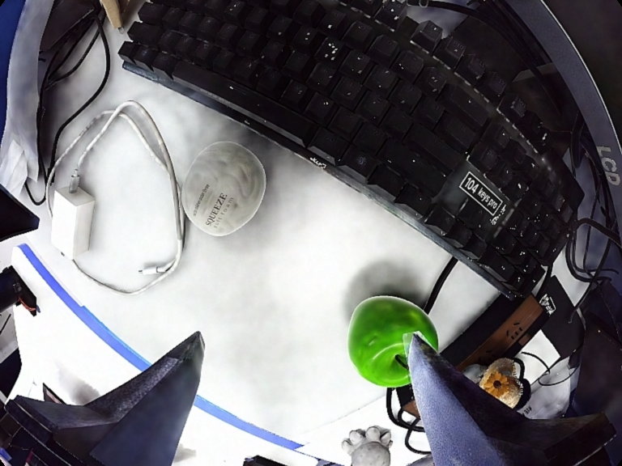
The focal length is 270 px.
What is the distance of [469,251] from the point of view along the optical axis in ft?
0.574

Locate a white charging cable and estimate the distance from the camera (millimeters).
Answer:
(168, 163), 166 millimeters

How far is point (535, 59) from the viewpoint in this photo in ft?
0.477

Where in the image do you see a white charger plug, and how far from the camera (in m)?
(78, 235), 0.203 m

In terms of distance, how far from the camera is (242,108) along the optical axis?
156 millimetres

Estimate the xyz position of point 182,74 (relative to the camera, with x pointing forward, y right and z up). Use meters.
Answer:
(0.149, -0.091, 0.112)

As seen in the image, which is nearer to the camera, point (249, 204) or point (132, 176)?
point (249, 204)

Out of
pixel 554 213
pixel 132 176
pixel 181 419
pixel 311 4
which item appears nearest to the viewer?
pixel 181 419

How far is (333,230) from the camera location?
0.219 m

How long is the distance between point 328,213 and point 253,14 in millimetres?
163

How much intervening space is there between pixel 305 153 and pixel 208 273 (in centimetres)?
14.3

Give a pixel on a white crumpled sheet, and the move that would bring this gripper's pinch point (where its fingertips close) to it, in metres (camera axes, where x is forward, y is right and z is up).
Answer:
(23, 147), offset (0.074, -0.354, 0.153)

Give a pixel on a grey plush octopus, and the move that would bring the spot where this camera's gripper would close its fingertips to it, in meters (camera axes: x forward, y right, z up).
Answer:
[362,454], offset (0.174, 0.074, -0.262)

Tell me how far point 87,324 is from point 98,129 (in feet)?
0.934

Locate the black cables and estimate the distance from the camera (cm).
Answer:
(40, 115), 16.9 cm

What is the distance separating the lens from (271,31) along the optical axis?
13.8 centimetres

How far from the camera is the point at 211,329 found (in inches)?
10.08

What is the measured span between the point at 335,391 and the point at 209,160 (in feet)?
0.930

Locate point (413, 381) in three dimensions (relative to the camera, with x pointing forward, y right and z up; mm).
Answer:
(85, 39, -57)

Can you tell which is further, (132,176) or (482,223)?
(132,176)

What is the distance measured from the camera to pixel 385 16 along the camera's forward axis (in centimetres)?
12.7

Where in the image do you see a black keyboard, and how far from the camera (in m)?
(439, 180), 0.160 m

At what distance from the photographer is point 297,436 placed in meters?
0.318
